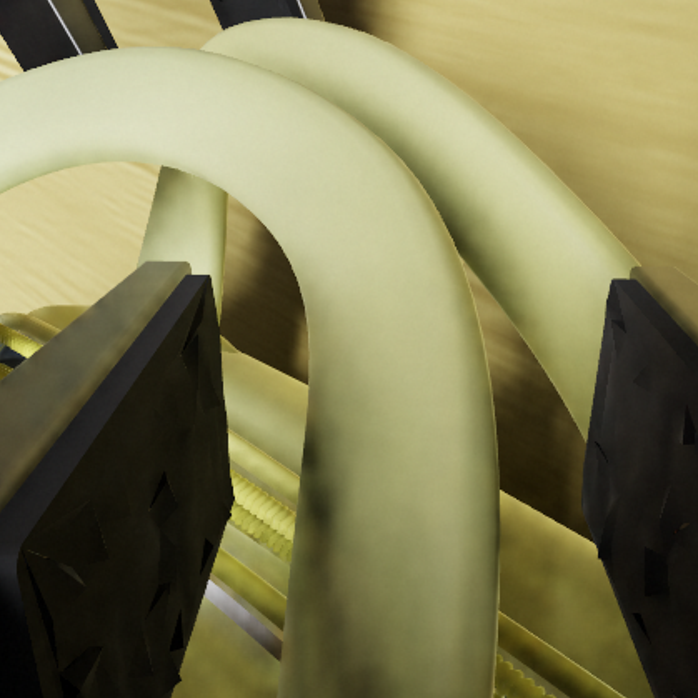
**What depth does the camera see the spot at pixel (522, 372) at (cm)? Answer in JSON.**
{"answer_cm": 18.5}

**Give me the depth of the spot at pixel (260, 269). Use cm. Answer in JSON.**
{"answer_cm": 24.8}

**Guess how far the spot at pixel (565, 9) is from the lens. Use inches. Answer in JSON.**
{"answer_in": 6.9}

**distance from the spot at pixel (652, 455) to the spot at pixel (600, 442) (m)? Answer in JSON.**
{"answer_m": 0.016}

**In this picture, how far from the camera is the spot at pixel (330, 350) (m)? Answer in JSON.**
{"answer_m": 0.081}

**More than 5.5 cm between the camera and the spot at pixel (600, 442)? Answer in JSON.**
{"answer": true}

